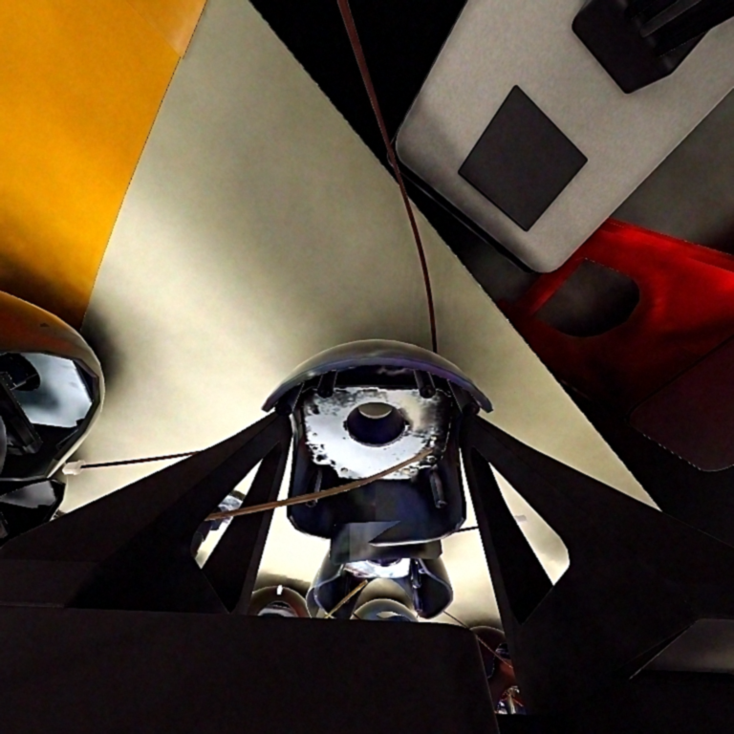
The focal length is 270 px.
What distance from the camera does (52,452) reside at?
12.4 cm

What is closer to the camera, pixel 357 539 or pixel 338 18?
pixel 357 539

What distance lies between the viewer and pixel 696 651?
39 mm

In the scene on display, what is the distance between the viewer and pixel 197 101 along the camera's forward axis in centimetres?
8.5

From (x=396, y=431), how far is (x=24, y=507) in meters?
0.243

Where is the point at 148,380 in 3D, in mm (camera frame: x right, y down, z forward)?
(-114, 7, 140)

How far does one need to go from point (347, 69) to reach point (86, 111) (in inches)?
31.16

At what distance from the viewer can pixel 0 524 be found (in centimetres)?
14.4

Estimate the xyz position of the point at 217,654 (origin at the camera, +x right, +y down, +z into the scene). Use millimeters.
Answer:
(-17, 33, 31)

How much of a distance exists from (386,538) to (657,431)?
63.3 cm

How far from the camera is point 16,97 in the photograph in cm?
8.5

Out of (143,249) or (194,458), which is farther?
(143,249)

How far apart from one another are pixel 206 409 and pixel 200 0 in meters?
0.152

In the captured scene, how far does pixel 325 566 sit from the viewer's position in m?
0.159

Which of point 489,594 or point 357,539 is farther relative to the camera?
point 489,594

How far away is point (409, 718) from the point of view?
26 millimetres

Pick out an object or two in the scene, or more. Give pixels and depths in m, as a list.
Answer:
- dark housing (355, 503): 0.119 m

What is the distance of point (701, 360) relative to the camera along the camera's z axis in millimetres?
408
